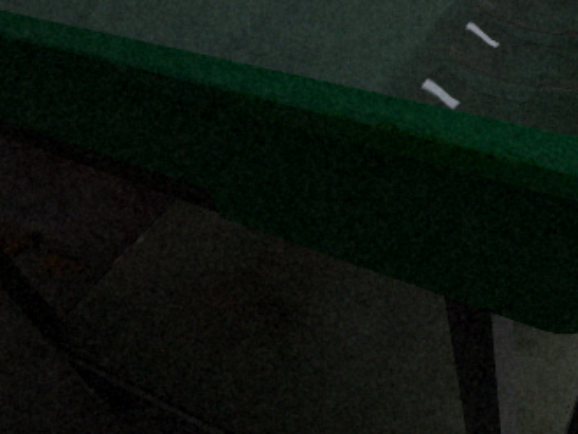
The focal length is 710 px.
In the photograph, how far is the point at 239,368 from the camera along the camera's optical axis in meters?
0.69

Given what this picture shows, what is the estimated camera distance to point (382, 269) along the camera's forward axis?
0.27m

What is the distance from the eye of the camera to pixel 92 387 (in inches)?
32.69

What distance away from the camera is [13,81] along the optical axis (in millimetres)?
338

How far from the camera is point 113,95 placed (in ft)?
0.97

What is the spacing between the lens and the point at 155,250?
82.0 cm

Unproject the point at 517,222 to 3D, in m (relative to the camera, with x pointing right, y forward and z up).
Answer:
(0.067, 0.202, -0.002)

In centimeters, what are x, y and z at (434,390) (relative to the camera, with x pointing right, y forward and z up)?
(12.9, 62.3, -15.1)

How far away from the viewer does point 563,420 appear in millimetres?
573

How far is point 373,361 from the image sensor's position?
25.95 inches

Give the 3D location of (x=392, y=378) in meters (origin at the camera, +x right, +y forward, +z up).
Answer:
(0.094, 0.642, -0.143)

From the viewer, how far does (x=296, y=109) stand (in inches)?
8.22
